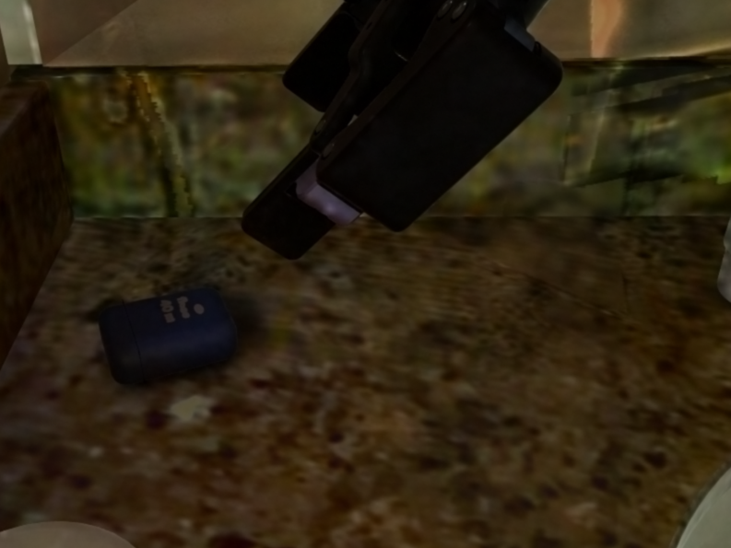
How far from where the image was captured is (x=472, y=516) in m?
0.313

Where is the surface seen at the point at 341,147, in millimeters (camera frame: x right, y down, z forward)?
(-6, -31, 226)

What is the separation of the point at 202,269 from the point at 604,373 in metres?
0.184

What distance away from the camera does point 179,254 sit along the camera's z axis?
17.51 inches

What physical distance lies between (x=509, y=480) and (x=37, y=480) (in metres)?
0.165

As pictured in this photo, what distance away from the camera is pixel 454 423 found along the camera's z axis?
0.350 meters

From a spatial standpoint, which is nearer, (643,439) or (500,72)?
(500,72)

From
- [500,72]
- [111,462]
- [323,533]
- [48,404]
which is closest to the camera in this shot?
[500,72]

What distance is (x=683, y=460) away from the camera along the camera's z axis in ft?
1.102

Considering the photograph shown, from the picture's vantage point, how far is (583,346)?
0.388 m

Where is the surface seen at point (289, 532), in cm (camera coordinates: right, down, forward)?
(-2.5, 8.5, 30.6)

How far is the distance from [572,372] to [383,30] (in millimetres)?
182

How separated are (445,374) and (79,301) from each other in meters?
0.167

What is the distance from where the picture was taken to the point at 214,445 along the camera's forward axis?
13.34 inches

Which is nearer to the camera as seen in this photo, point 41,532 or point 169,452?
point 41,532

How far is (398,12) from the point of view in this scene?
0.805ft

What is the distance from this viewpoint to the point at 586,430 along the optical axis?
0.348m

